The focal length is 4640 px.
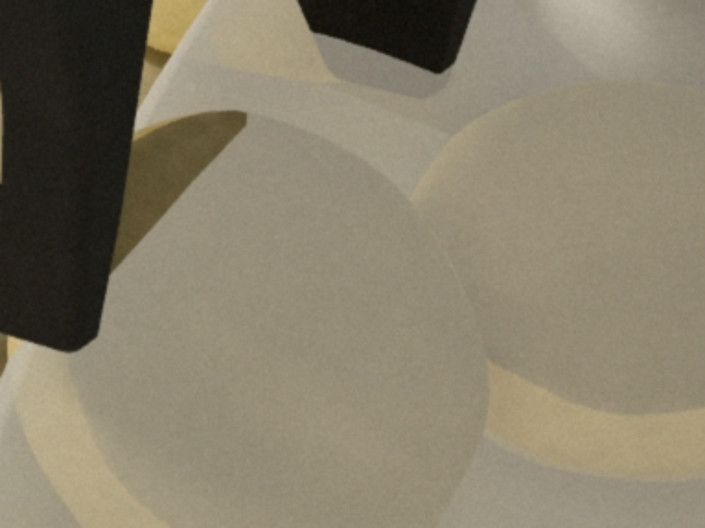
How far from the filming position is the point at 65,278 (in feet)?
1.454

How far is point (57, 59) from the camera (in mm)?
418

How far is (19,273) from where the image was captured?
44.7 centimetres

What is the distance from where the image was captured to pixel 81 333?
0.449 m

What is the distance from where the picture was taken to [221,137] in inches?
19.13

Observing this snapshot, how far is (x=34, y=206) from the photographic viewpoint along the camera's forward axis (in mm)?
439

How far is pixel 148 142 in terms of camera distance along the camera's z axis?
0.481 metres

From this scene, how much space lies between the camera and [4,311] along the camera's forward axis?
0.453m

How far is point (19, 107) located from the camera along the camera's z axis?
43.0 cm
